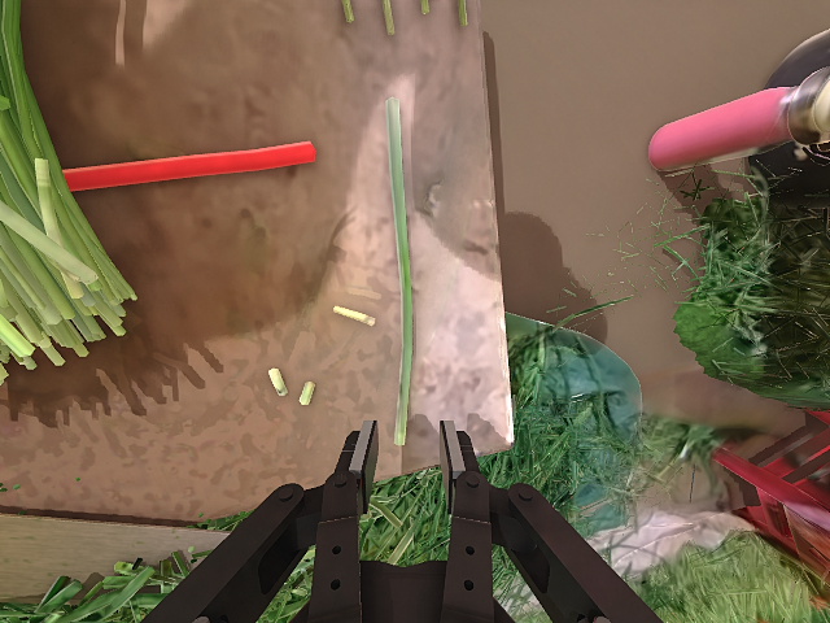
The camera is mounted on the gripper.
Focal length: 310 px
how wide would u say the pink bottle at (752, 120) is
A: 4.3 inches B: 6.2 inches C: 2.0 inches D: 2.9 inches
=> D
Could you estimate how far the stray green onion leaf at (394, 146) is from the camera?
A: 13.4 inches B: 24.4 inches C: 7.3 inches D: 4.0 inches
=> C
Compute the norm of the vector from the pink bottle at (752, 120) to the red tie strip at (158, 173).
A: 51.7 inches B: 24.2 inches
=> B
